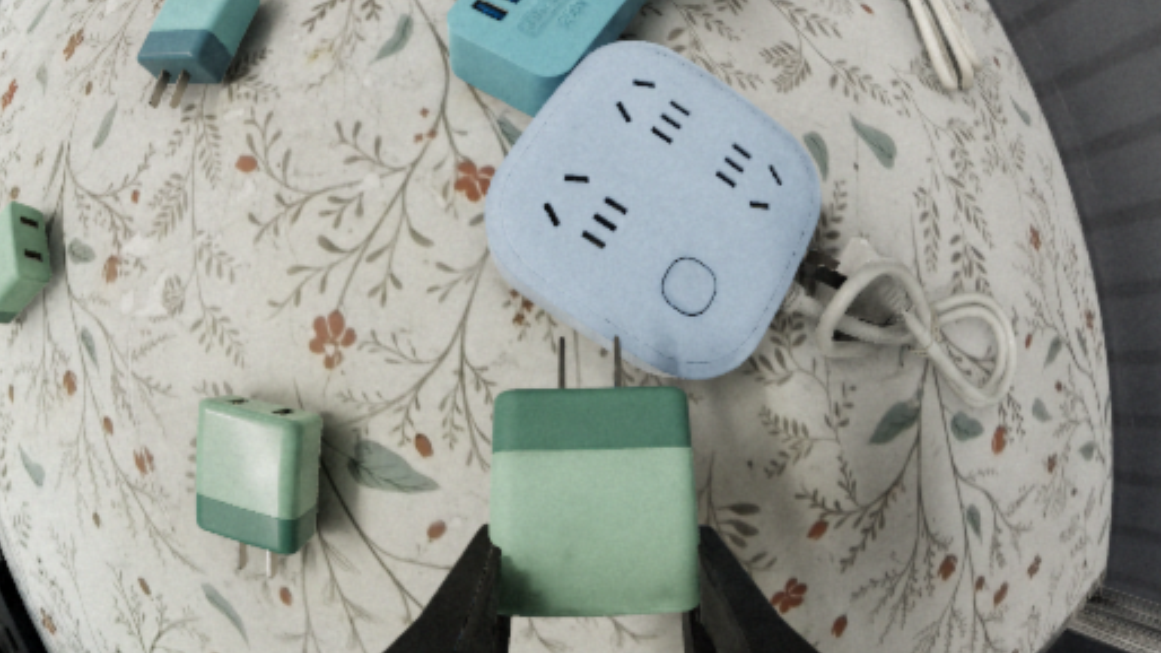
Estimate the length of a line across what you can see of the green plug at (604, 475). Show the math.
Actual size ≈ 3.9 cm
Edge pixels: (490, 475), (695, 475)
Apparent size = 695 - 490 = 205 px
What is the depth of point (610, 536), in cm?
8.6
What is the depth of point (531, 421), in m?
0.10
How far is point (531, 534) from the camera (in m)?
0.09
